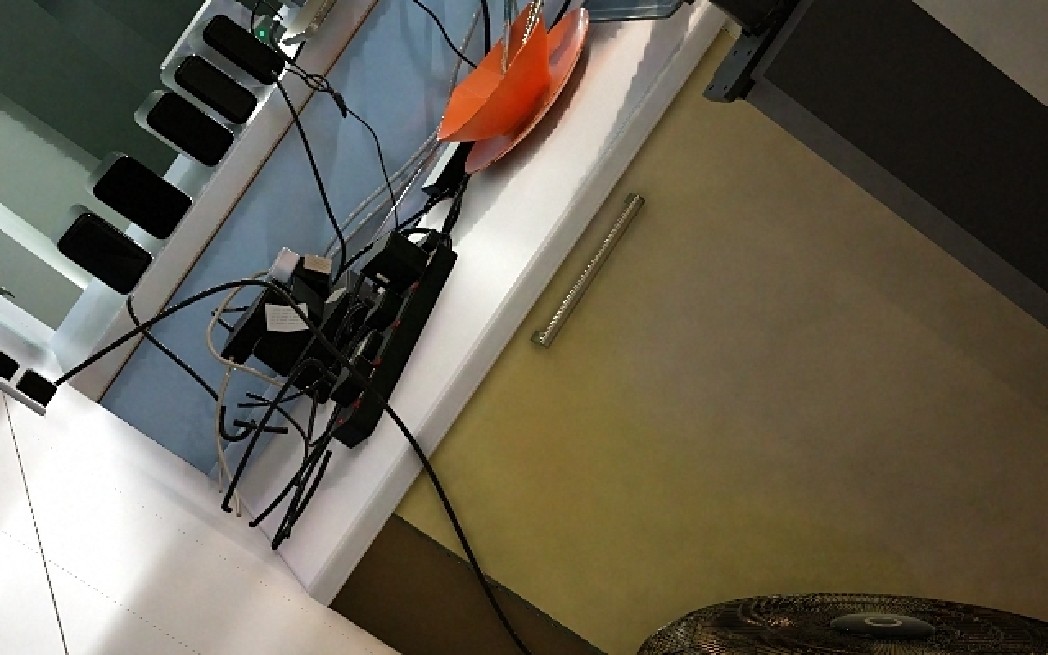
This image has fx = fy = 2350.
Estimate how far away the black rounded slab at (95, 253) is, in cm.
290.3
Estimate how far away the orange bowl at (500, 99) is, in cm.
272.5
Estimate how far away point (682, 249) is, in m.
2.461
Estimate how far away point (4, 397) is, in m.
2.337
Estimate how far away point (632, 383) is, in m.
2.462
